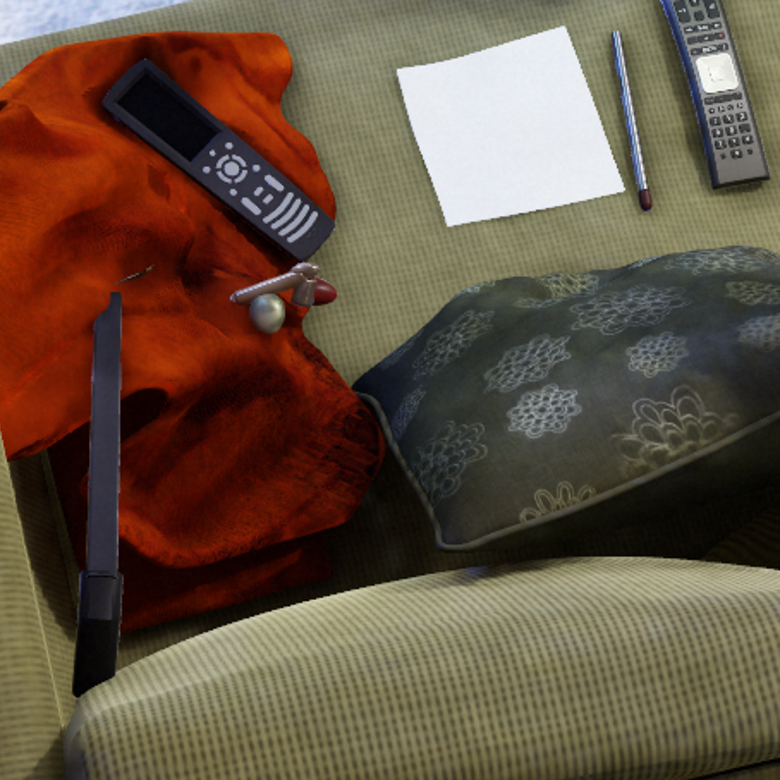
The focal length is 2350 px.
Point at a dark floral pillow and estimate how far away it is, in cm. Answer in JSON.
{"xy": [488, 411], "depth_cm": 169.3}
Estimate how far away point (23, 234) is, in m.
1.868
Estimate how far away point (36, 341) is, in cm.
184.5
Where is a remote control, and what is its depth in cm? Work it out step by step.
Location: (732, 157)
Edges: (692, 96), (745, 82)
Span in the image = √((745 - 692)² + (96 - 82)²) = 55 px
True span ≈ 5.1 cm
Depth = focal length · true span / span in the image = 2350 · 5.1 / 55 = 217.9 cm
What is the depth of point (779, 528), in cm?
185.6
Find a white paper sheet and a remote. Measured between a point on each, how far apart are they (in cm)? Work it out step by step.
White paper sheet: at (487, 152), depth ≈ 210.0 cm
Remote: at (232, 167), depth ≈ 203.4 cm
Gap in the image plane ≈ 22.9 cm
Depth gap = 210.0 - 203.4 = 6.6 cm
Distance = √(gap in the image plane² + depth gap²) = √(22.9² + 6.6²) = 23.8 cm
